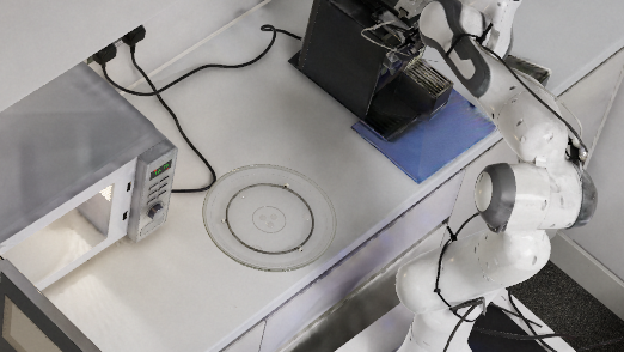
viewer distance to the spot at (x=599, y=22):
4.65 m
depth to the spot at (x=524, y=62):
4.47 m
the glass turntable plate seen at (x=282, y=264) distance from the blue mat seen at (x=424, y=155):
0.44 m
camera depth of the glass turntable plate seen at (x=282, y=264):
4.07 m
